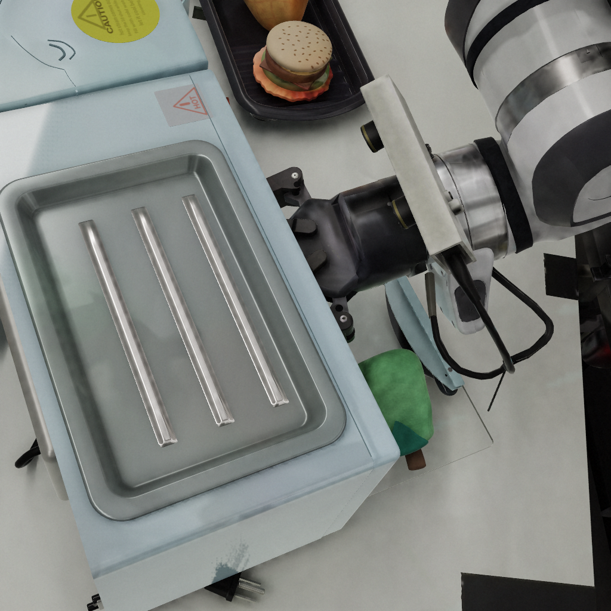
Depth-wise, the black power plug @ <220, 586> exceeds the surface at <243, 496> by 6.1 inches.
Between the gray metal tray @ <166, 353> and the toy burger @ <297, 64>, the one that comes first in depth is the gray metal tray.
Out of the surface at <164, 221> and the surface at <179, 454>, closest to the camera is the surface at <179, 454>.
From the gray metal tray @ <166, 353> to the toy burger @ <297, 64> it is 16.9 inches.
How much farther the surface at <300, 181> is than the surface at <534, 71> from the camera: 4.9 inches.
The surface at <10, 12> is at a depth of 22.4 inches.
